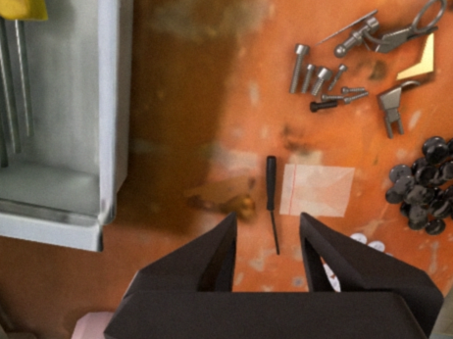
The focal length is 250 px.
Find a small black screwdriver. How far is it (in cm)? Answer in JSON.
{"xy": [271, 173], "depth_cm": 17.6}
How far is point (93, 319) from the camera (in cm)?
23.0
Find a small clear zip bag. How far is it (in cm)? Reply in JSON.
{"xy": [308, 190], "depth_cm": 18.1}
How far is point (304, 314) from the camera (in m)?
0.058
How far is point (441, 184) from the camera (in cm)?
18.5
